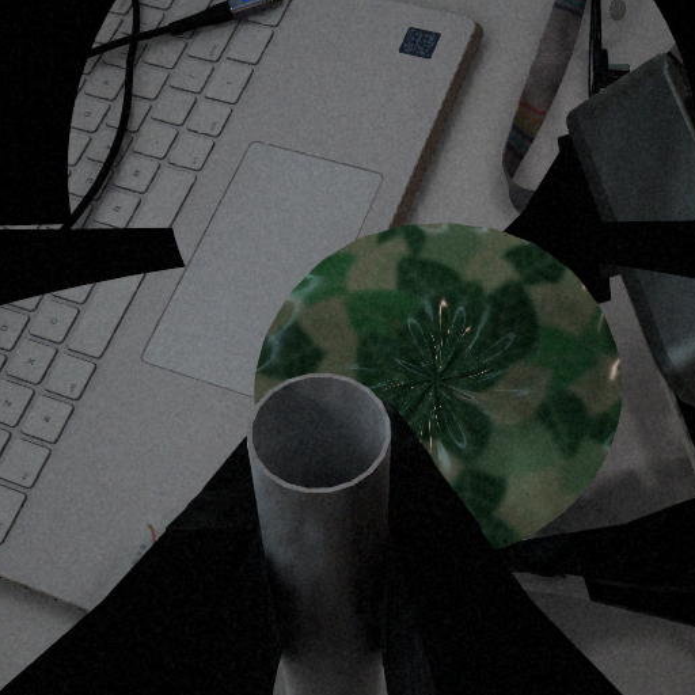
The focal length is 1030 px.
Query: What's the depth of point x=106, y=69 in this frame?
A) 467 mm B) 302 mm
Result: A
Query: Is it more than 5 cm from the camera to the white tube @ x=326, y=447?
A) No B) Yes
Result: B
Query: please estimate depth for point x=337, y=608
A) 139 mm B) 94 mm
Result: B
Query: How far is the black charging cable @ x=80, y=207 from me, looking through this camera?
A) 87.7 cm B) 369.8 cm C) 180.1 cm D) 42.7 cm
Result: D
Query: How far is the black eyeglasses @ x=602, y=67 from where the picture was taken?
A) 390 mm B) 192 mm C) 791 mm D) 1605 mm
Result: A
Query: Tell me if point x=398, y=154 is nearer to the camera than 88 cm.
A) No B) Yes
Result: B
